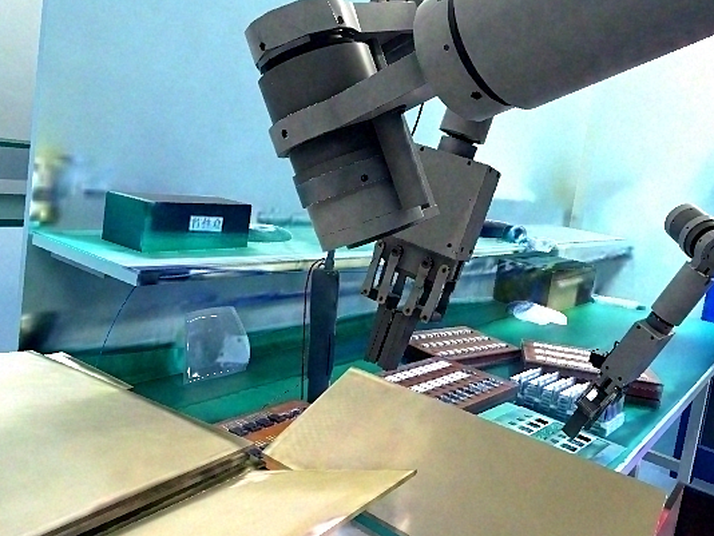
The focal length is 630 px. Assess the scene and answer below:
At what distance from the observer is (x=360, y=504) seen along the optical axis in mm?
342

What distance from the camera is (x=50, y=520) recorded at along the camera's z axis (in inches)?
14.10

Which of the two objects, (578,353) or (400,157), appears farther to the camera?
(578,353)

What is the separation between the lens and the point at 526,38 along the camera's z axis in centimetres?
23.8

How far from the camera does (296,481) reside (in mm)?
406

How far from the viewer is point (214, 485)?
438 millimetres

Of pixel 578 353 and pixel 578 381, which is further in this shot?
pixel 578 353

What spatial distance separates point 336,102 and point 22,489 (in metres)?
0.282

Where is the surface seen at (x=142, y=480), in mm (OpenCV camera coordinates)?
(-131, 129, 407)

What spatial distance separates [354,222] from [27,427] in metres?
0.275

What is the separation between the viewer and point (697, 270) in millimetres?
858

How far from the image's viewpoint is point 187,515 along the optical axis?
1.238ft

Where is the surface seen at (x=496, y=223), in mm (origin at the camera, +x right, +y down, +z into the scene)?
(394, -126, 1755)

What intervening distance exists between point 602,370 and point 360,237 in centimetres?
70.0

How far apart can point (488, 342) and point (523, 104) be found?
1.301 m

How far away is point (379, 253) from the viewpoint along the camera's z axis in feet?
2.053

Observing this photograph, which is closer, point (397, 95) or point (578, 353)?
point (397, 95)
